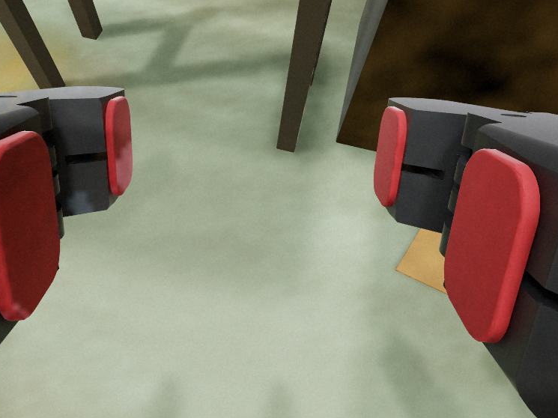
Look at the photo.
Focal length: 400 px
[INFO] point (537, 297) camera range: 6.8 cm.
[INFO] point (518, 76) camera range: 56.4 cm.
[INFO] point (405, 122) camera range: 13.3 cm.
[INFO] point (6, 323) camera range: 7.0 cm.
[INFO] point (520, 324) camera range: 7.0 cm.
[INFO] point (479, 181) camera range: 8.2 cm.
